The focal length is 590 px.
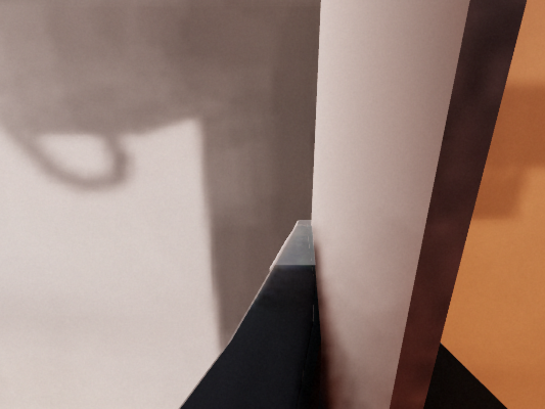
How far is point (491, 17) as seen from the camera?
17 millimetres

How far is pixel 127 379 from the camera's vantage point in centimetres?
19.4

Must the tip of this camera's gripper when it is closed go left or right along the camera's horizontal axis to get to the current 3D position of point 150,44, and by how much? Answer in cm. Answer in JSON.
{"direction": "left", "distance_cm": 3.3}

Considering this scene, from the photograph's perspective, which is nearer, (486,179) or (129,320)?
(486,179)

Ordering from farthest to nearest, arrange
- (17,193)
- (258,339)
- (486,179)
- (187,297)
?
1. (187,297)
2. (17,193)
3. (486,179)
4. (258,339)

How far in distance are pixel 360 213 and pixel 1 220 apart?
5.57 inches

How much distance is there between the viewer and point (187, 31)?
0.124 m

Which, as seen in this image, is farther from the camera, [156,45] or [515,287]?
[156,45]

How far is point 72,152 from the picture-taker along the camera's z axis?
0.143 meters

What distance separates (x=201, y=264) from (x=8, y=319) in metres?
0.063

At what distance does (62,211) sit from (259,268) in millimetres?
54

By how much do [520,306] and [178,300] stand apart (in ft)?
0.321

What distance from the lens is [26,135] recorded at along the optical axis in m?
0.140

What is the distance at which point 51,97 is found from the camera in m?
0.134

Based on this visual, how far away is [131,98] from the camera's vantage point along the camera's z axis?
0.439 feet

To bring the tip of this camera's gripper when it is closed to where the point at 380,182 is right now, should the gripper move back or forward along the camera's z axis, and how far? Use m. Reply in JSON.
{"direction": "back", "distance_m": 0.066}

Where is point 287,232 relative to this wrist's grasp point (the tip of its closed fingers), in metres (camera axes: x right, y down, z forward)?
(-0.003, 0.000, 0.061)

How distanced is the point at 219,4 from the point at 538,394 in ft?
0.338

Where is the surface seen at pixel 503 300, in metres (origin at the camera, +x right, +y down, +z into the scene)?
(0.041, 0.017, 0.105)

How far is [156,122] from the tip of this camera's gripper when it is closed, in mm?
60

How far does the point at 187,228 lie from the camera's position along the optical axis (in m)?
0.156

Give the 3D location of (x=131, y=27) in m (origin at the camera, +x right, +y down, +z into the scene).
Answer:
(-0.029, -0.037, 0.124)

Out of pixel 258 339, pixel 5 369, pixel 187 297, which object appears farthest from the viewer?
pixel 5 369

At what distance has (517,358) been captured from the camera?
0.115 meters

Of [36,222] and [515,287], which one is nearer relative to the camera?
[515,287]

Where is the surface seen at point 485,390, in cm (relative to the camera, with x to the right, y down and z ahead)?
(2.1, 1.8, 5.8)

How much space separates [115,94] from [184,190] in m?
0.029
